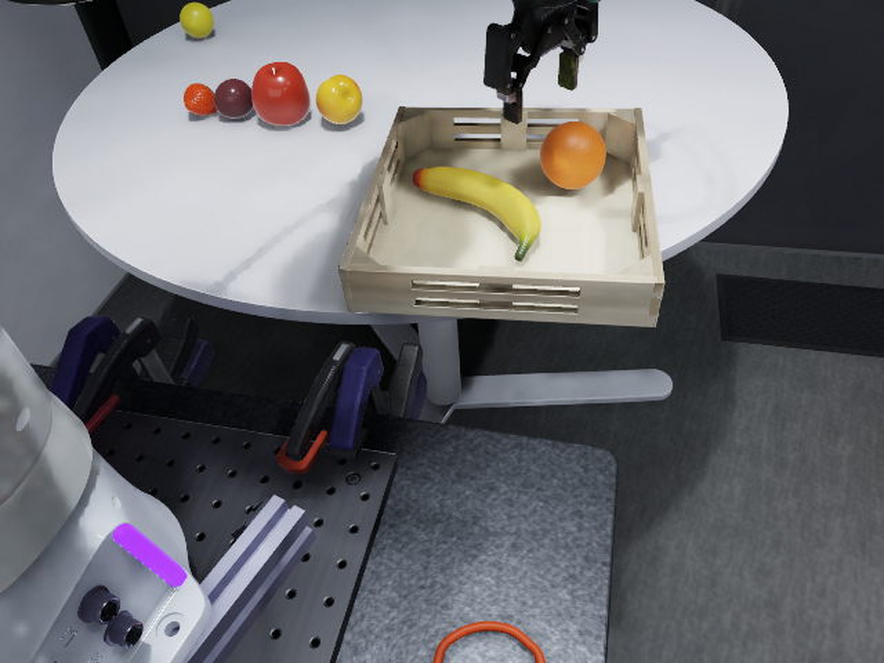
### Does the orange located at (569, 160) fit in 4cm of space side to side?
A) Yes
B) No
B

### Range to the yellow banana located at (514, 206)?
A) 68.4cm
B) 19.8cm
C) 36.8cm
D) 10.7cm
A

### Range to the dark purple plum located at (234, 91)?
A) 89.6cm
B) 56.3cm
A

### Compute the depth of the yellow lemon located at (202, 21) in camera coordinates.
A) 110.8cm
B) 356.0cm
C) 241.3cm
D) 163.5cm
A

